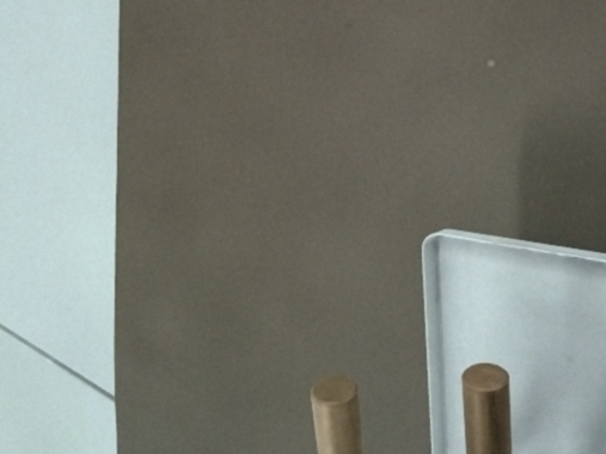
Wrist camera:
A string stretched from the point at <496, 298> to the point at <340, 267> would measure 15.1 centimeters.
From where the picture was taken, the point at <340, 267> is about 47.8 centimeters away.
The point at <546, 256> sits 32.0 centimeters from the camera.
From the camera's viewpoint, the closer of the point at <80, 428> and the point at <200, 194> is the point at <200, 194>.
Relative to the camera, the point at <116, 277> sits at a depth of 62.6 centimeters.
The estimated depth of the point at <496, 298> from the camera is 34.4 centimeters.
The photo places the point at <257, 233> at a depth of 51.4 centimeters.
